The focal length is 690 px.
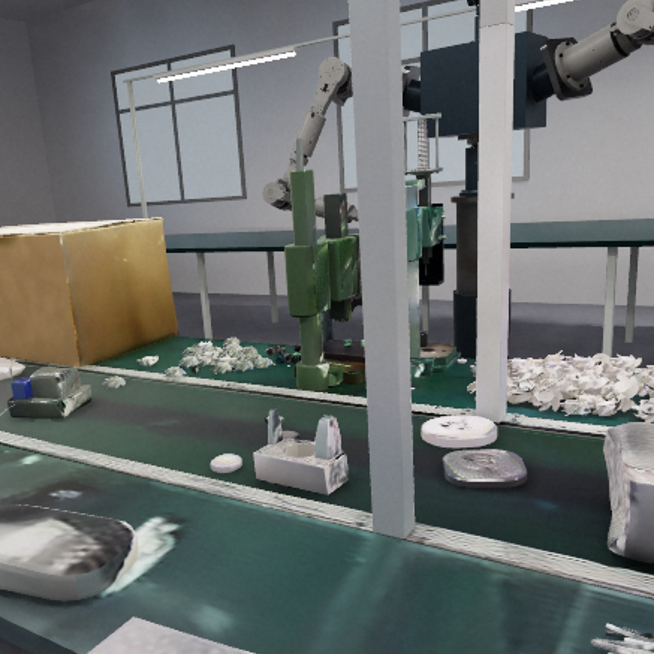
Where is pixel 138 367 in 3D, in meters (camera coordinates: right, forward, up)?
(-0.475, 1.694, -0.103)

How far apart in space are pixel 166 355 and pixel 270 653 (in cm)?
124.0

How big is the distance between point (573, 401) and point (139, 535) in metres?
0.781

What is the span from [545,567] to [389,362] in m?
0.276

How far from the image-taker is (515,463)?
1.030 m

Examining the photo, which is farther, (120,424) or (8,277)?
(8,277)

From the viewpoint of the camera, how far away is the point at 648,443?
85.8 cm

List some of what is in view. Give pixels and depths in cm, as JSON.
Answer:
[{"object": "grey stepped machine", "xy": [56, 398], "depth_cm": 136.2}, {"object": "green machine column", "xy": [315, 292], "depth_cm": 140.2}, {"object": "large brown carton", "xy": [17, 303], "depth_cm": 178.2}, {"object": "small pronged block", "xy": [318, 473], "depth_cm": 96.9}, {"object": "white oval lid", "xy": [475, 428], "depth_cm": 115.6}]

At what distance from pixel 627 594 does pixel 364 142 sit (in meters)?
0.533

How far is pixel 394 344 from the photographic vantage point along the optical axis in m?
0.787

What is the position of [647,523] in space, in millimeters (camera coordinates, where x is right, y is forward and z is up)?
(328, 756, -206)

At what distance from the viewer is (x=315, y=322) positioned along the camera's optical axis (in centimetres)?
141.7

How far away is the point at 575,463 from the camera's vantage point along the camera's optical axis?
105.5 cm

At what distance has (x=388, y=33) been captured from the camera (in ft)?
2.364

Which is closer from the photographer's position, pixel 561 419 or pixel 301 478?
pixel 301 478

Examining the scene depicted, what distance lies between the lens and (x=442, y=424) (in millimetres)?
1182

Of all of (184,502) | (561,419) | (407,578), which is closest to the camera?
(407,578)

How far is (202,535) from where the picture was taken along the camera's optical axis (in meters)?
0.863
